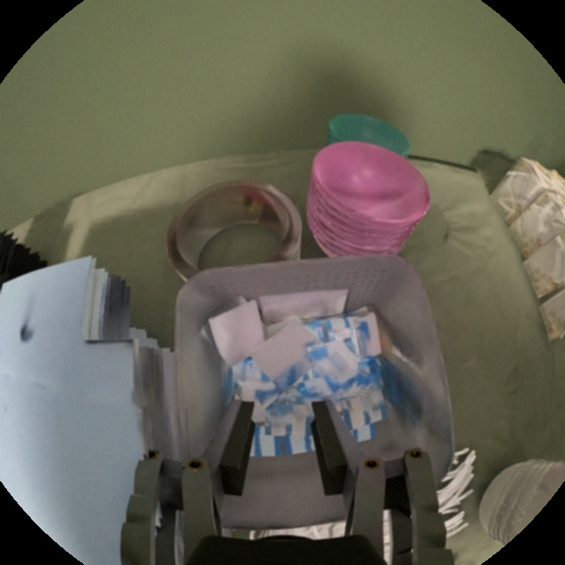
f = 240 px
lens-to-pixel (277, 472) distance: 0.126 meters
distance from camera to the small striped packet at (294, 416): 0.137 meters
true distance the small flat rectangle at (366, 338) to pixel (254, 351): 0.078 meters
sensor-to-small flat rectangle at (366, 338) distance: 0.156 meters
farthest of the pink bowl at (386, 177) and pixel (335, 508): The pink bowl at (386, 177)
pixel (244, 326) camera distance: 0.147 meters
